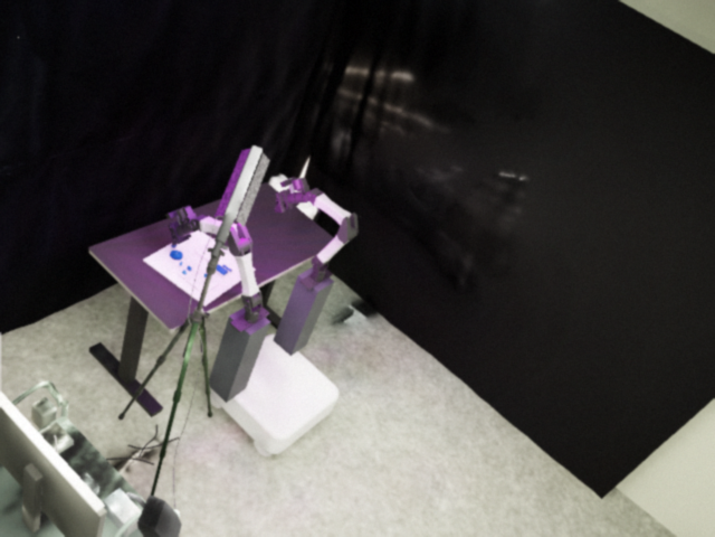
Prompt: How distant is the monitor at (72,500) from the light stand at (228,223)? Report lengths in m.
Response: 1.18 meters

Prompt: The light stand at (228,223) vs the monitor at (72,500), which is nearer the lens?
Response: The monitor

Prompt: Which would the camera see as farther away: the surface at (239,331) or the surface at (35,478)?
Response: The surface at (239,331)

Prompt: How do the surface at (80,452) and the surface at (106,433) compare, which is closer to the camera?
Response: The surface at (80,452)

